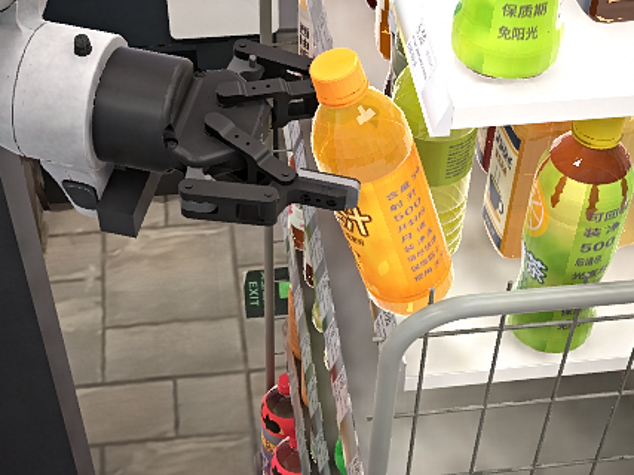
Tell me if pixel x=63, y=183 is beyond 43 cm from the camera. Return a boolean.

true

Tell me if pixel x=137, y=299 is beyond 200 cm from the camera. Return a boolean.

true

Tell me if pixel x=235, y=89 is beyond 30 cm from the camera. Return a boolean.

true

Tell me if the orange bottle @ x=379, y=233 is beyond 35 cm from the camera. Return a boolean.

true

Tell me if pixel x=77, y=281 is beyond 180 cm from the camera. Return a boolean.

true

